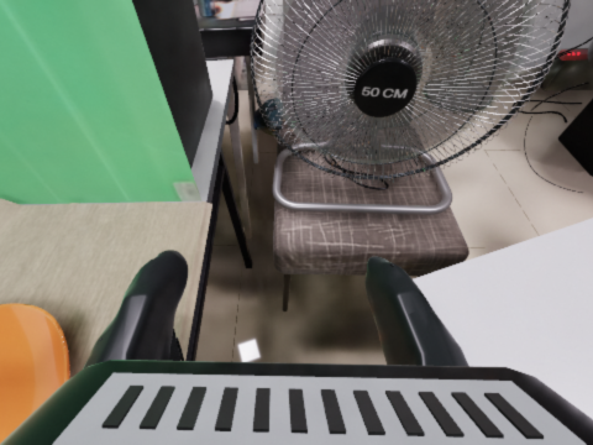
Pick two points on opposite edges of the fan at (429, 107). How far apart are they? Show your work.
Actual size ≈ 48.4 cm
Opposite edges: (258, 107), (523, 107)
Apparent size = 523 − 258 = 265 px
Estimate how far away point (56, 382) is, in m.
0.23
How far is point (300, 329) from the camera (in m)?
0.99
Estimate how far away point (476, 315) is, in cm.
25.8
